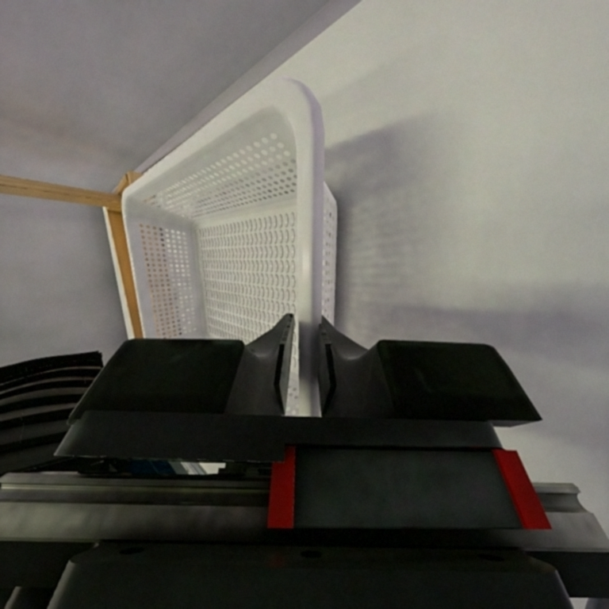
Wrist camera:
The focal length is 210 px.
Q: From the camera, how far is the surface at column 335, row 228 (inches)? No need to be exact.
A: 7 in
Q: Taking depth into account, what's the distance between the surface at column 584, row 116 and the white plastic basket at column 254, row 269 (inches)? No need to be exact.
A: 11 in
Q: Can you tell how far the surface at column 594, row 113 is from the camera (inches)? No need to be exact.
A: 4 in
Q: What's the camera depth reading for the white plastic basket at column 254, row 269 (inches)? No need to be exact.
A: 11 in
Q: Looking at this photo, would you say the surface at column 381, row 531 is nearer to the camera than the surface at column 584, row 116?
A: Yes
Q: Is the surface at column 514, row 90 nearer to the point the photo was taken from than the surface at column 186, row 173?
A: Yes
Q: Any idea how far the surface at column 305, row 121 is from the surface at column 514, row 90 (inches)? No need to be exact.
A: 5 in
